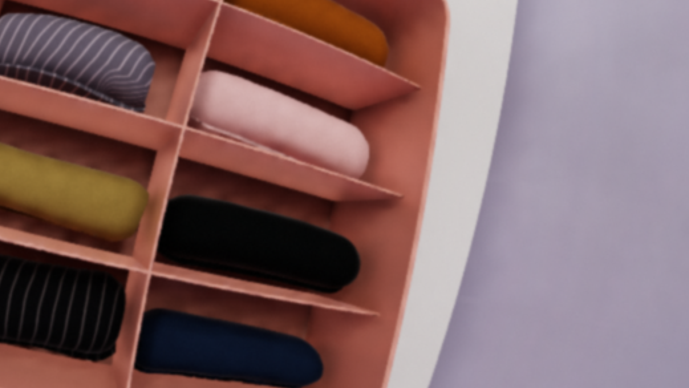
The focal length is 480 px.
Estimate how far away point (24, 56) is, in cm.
17.7
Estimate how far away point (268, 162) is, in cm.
22.0
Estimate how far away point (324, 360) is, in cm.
26.1
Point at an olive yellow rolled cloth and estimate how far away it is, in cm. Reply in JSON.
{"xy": [113, 206], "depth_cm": 19.8}
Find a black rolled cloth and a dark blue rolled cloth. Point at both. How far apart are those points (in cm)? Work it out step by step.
Black rolled cloth: at (206, 241), depth ≈ 20.5 cm
Dark blue rolled cloth: at (263, 355), depth ≈ 23.2 cm
Offset across the image ≈ 6.3 cm
Depth offset = 23.2 − 20.5 = 2.7 cm
Distance = √(offset across the image² + depth offset²) = √(6.3² + 2.7²) = 6.9 cm
